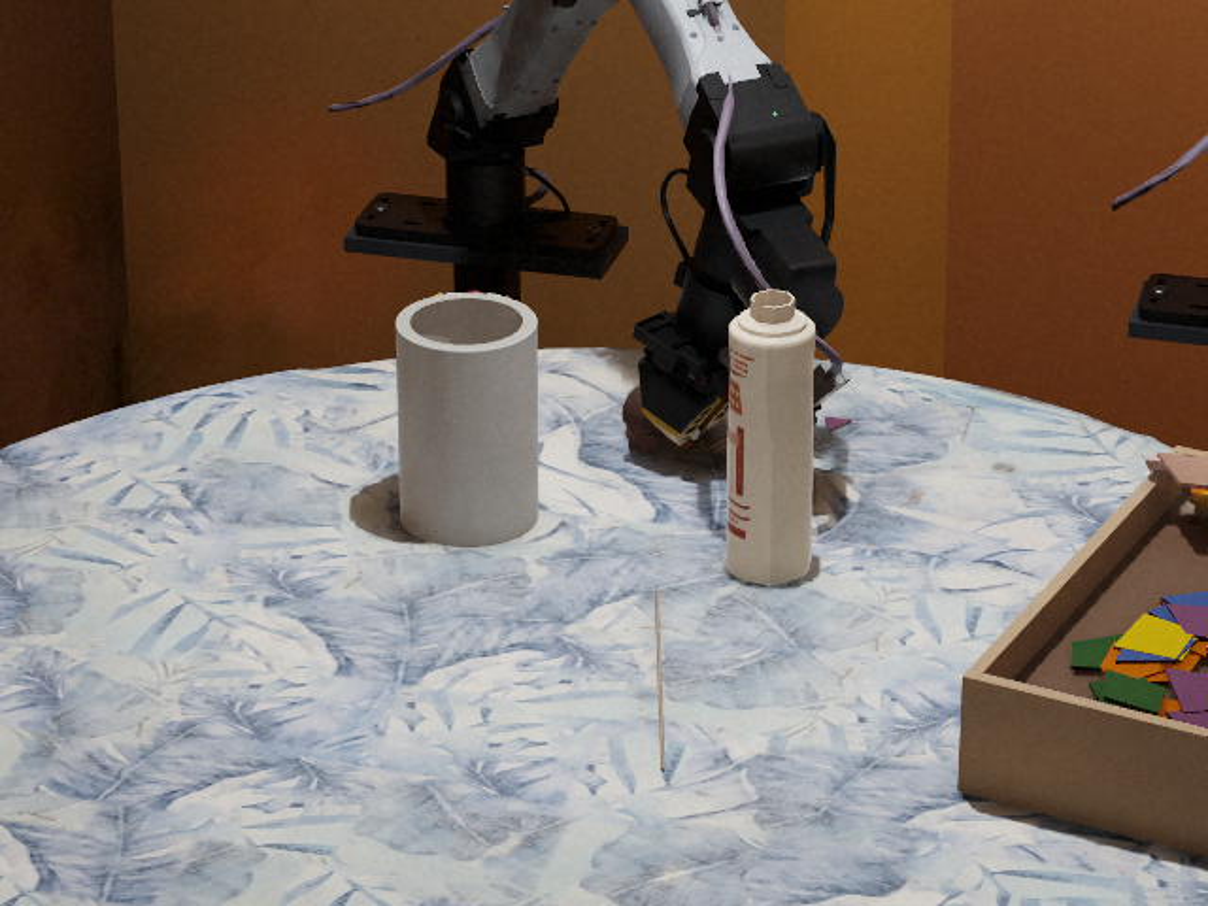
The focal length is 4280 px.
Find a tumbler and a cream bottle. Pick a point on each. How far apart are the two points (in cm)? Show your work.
Tumbler: at (465, 350), depth ≈ 285.2 cm
Cream bottle: at (767, 435), depth ≈ 281.6 cm
Offset across the image ≈ 20.8 cm
Depth offset = 285.2 − 281.6 = 3.6 cm
Distance = √(offset across the image² + depth offset²) = √(20.8² + 3.6²) = 21.1 cm
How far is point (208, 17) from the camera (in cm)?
394.1
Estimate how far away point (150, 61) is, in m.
3.988
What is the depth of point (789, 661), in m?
2.774
